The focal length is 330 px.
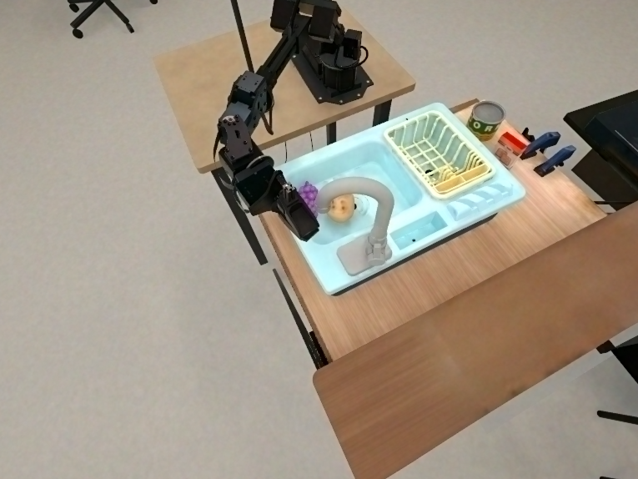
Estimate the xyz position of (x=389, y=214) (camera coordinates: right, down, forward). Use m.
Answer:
(0.084, -0.031, 0.392)

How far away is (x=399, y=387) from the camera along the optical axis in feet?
1.353

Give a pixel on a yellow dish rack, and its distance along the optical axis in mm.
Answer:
(459, 180), 570 mm

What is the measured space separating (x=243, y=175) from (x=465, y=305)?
1.132 feet

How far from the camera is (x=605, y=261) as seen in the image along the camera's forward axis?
47.5cm

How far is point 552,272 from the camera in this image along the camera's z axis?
47.2 centimetres

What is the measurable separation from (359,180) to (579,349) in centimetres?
36.6

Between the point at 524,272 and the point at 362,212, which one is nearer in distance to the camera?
the point at 524,272

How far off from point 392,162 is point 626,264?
38.4 cm

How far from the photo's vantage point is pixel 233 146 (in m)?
0.382

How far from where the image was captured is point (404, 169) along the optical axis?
0.589 metres

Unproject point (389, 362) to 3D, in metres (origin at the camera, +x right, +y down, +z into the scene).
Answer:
(0.093, 0.161, 0.427)

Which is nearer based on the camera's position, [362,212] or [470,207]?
[470,207]

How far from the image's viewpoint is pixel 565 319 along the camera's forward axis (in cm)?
44.1

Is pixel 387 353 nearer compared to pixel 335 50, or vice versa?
pixel 387 353

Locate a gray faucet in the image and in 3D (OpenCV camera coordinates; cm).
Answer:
(349, 188), at (3.3, -5.5, 35.3)

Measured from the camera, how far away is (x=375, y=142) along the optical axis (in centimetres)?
62.3

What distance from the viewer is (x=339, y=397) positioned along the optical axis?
41.0cm

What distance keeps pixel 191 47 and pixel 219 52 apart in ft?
0.302
